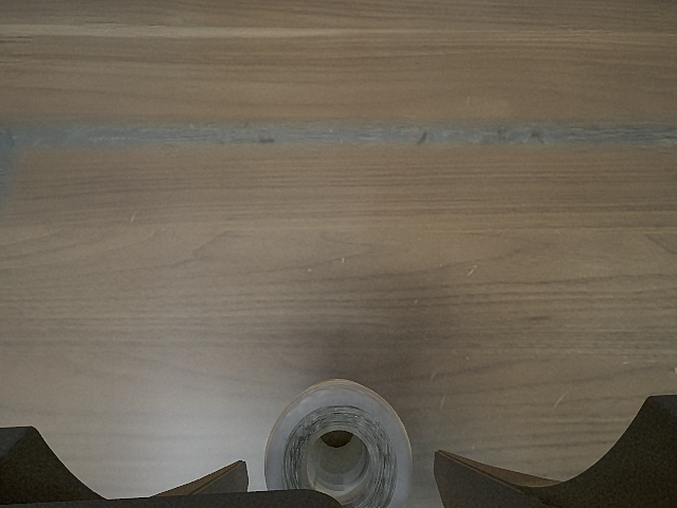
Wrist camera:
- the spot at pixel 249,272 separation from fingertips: 13.1 centimetres
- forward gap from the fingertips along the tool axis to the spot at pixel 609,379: 6.8 centimetres
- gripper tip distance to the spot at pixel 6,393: 20.4 centimetres
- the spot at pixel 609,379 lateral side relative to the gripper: right
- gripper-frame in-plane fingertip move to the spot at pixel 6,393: 18.9 centimetres to the left, then 2.4 centimetres down
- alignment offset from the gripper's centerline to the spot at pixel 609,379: 16.2 centimetres to the right, then 2.1 centimetres down
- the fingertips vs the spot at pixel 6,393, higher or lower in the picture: lower
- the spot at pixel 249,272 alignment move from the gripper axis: 5.4 centimetres to the left, then 3.0 centimetres up
